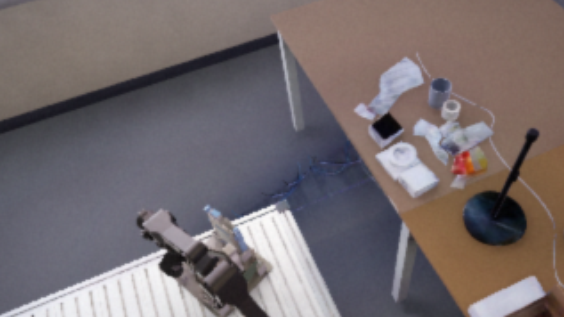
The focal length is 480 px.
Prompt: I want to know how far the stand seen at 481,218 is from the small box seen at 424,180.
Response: 0.22 m

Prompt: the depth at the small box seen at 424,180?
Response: 1.57 m

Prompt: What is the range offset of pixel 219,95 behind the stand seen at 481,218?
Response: 1.62 m

